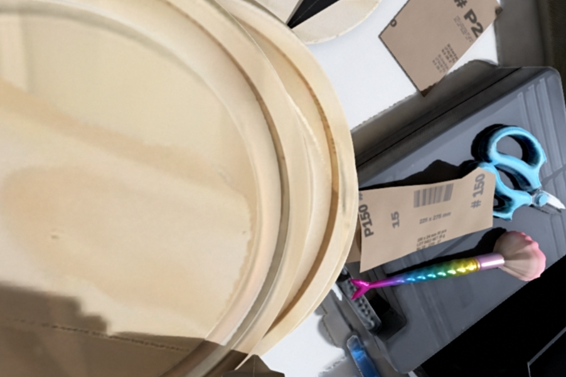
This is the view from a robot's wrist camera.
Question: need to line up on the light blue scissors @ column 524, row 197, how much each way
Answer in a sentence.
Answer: Correction is 26.5 cm to the right and 8.0 cm up.

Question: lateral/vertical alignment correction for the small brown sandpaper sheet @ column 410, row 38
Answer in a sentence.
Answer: Go 15.2 cm to the right and 23.8 cm up.

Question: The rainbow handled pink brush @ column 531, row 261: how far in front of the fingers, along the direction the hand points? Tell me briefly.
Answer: 15.6 cm ahead.

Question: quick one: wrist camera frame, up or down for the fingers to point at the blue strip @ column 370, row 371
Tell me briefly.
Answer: Down, toward the blue strip @ column 370, row 371.

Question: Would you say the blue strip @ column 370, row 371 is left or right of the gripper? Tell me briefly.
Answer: Right for the blue strip @ column 370, row 371.

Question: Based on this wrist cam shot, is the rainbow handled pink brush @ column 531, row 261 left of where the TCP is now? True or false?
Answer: false

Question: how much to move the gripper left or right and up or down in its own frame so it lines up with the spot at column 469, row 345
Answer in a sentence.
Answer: Aligning the claw with the spot at column 469, row 345 in gripper coordinates takes 23.7 cm to the right and 8.5 cm down.

